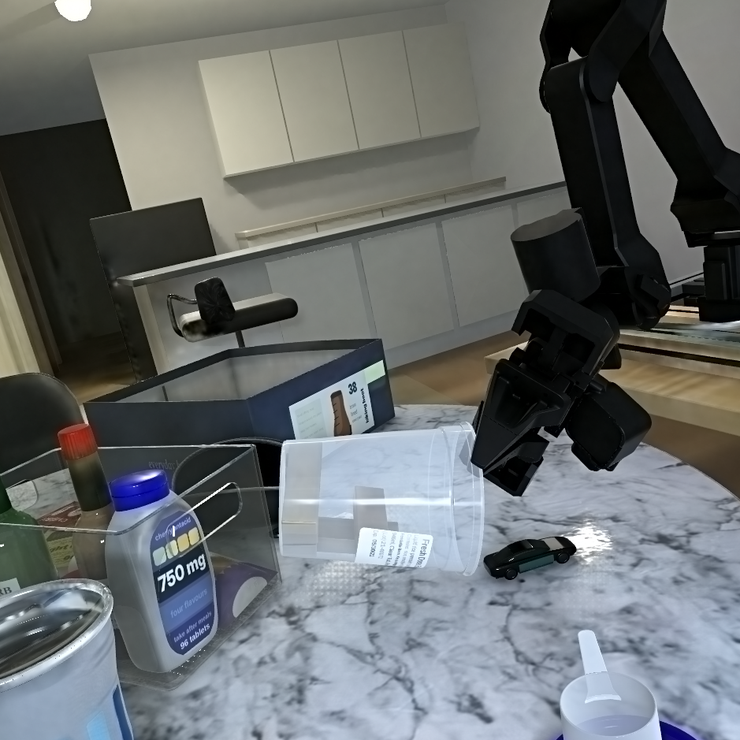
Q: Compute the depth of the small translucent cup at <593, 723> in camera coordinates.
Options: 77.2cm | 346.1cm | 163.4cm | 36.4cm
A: 36.4cm
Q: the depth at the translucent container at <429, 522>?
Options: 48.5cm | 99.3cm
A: 48.5cm
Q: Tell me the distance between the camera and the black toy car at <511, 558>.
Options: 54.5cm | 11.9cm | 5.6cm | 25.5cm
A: 54.5cm
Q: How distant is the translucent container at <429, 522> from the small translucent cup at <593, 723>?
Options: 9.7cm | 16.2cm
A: 16.2cm
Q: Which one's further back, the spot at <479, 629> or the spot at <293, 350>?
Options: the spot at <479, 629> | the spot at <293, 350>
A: the spot at <293, 350>
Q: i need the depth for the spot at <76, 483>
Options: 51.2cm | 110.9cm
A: 51.2cm
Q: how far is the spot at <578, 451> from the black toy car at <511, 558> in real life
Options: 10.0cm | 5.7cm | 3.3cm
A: 10.0cm
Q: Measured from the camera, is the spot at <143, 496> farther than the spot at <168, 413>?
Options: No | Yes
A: No
